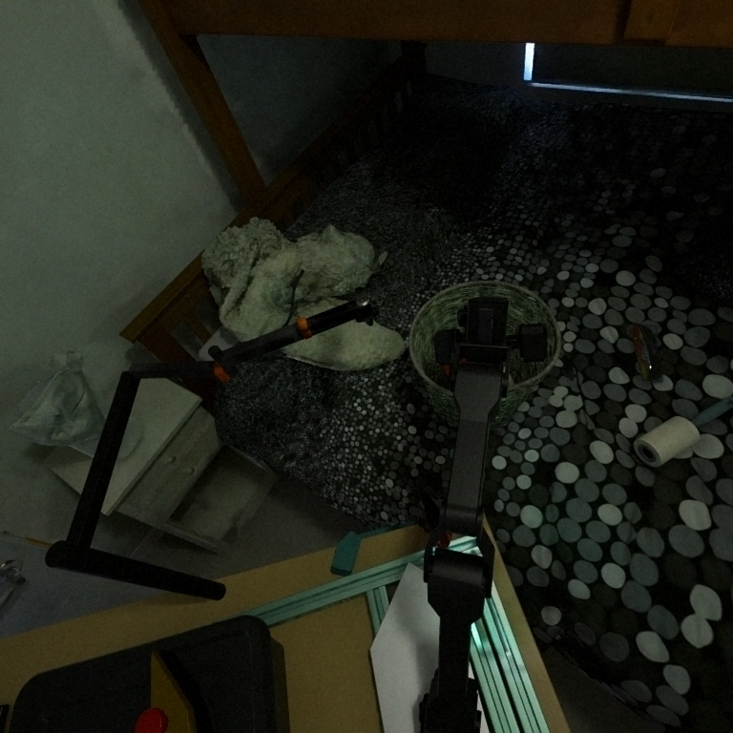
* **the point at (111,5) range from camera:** 109 cm
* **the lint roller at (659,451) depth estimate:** 84 cm
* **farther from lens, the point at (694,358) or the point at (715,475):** the point at (694,358)
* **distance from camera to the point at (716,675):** 75 cm
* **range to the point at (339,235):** 122 cm
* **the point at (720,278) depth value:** 100 cm
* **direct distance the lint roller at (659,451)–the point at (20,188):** 155 cm
